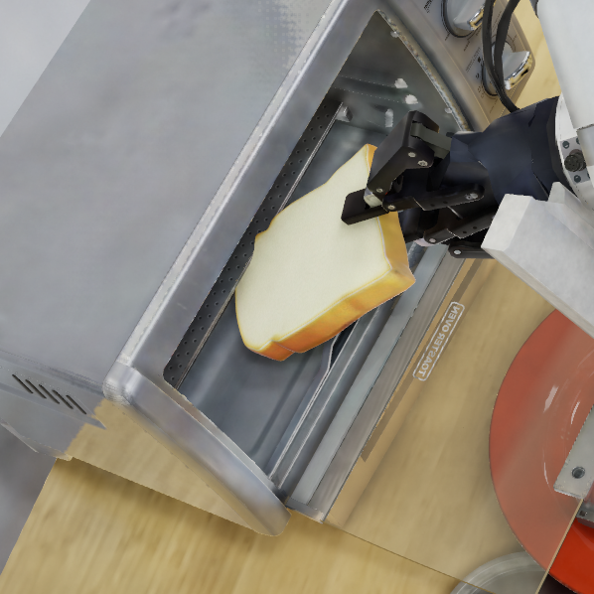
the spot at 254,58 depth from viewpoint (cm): 105.9
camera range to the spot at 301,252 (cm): 113.1
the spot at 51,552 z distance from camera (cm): 122.3
